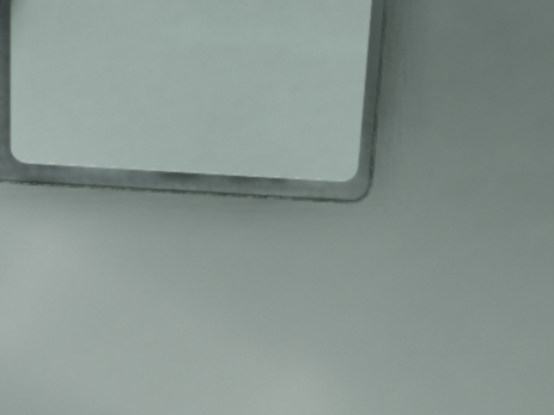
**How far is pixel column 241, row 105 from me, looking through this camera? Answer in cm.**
~17 cm

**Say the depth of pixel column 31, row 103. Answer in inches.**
~7 in

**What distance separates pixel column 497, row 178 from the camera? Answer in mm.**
~188 mm

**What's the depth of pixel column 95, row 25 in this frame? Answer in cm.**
~17 cm

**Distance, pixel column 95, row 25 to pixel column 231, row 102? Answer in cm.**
~2 cm

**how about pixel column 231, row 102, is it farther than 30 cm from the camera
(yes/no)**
no

